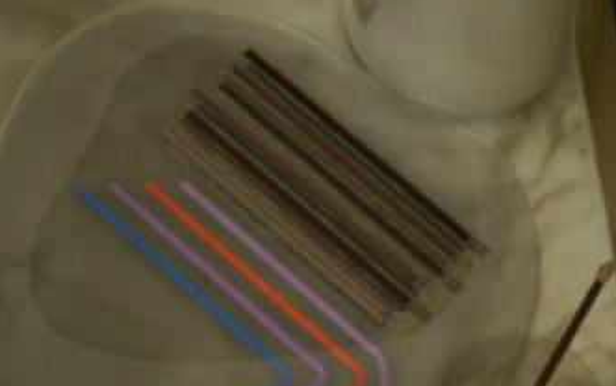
i need the depth for the spot at pixel (472,69)
1: 137 centimeters
2: 216 centimeters
3: 340 centimeters

2

i need the depth for the spot at pixel (407,75)
1: 218 centimeters
2: 148 centimeters
3: 322 centimeters

1

i need the depth for the spot at pixel (611,73)
1: 104 centimeters
2: 51 centimeters
3: 436 centimeters
4: 213 centimeters

4

i need the depth for the spot at pixel (602,28)
1: 544 centimeters
2: 866 centimeters
3: 342 centimeters
4: 215 centimeters

4

i need the depth for the spot at pixel (216,316)
1: 344 centimeters
2: 211 centimeters
3: 561 centimeters

2

i need the depth for the spot at pixel (128,205)
1: 142 centimeters
2: 215 centimeters
3: 93 centimeters
4: 326 centimeters

2

Is the separation between the spot at pixel (457,95) and the camera under 420 centimeters?
1: No
2: Yes

2

In three-dimensional space, how far apart are the spot at pixel (407,75) and the spot at pixel (602,28)?
1: 6 centimeters
2: 25 centimeters
3: 12 centimeters

3

